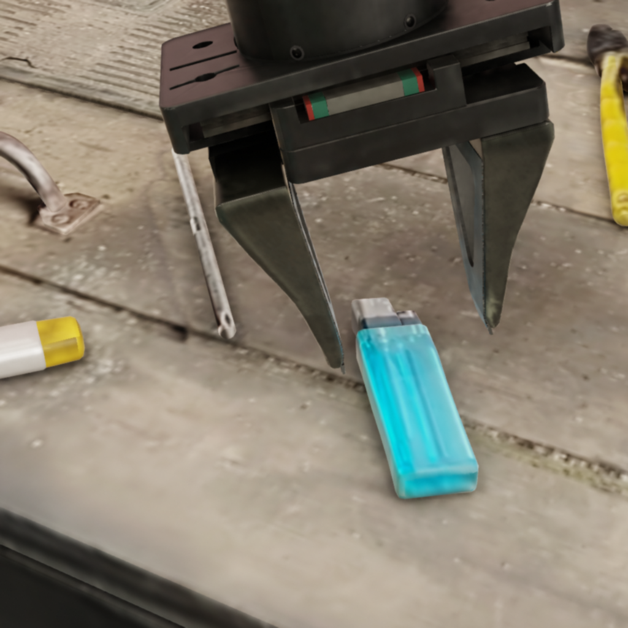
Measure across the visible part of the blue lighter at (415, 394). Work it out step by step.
Physical size ≈ 2.4 cm
Opposite edges: (371, 407), (448, 385)
Size in pixels = √((448 − 371)² + (407 − 385)²) = 80 px
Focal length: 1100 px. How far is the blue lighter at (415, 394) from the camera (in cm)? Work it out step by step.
Distance = focal length × physical size ÷ size in pixels = 1100 × 2.4 ÷ 80 = 33.0 cm
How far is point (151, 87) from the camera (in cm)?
52.1
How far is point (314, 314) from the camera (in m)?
0.311
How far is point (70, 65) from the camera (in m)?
0.540
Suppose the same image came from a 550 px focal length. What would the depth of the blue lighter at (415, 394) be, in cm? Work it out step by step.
Distance = focal length × physical size ÷ size in pixels = 550 × 2.4 ÷ 80 = 16.5 cm
